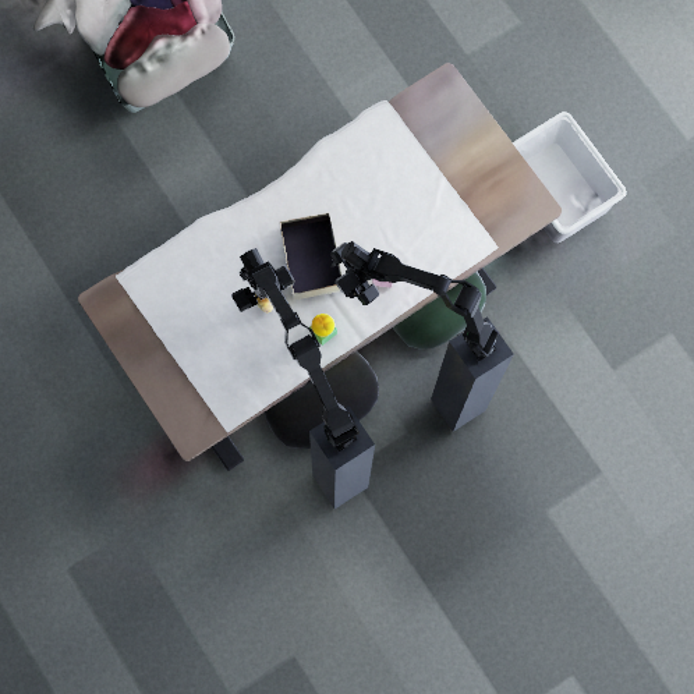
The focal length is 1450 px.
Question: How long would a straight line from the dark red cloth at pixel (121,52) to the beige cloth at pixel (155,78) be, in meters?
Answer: Just about 0.16 meters.

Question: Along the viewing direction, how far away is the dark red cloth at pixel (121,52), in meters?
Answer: I'd say 5.24 meters.

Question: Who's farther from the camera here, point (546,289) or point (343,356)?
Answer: My answer is point (546,289).

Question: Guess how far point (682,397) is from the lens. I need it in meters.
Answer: Roughly 5.16 meters.

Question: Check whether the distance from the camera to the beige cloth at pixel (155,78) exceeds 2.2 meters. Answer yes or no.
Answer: Yes

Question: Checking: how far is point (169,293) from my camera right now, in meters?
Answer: About 4.45 meters from the camera.

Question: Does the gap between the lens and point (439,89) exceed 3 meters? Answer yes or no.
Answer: Yes

